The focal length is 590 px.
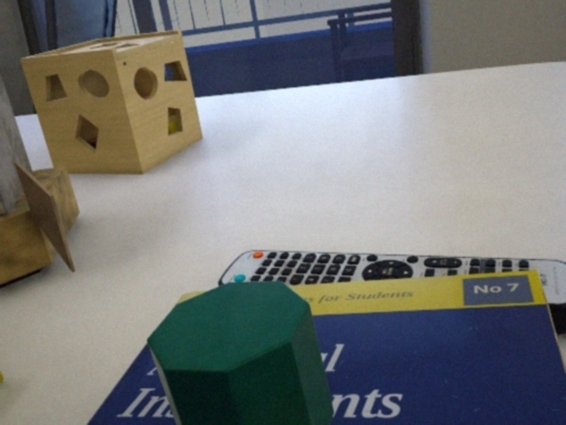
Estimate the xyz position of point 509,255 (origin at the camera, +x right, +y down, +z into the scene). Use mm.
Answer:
(150, 28, 392)

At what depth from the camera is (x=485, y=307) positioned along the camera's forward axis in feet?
0.81

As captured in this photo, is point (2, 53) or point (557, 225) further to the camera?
point (2, 53)

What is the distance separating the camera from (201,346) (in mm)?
140

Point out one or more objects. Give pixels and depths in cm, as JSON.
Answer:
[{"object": "brown cardboard", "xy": [49, 195], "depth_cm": 43.3}, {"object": "wooden shape sorter cube", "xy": [112, 103], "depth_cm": 65.3}]

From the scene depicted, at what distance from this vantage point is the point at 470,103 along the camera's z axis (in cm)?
75.7

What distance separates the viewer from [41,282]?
456 mm

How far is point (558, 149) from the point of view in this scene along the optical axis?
1.829ft

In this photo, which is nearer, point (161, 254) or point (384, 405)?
point (384, 405)

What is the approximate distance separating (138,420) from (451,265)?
0.659 ft

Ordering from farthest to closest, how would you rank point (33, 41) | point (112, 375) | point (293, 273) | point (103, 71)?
point (33, 41), point (103, 71), point (293, 273), point (112, 375)

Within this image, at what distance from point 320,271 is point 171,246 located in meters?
0.17

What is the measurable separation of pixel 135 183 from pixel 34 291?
9.07 inches

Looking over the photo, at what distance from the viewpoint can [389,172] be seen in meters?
0.57

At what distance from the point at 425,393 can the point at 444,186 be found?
1.096 feet

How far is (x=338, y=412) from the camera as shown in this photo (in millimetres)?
207

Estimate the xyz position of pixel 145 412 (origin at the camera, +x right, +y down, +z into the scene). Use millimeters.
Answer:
(-54, 78, 230)

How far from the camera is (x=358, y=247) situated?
433 millimetres
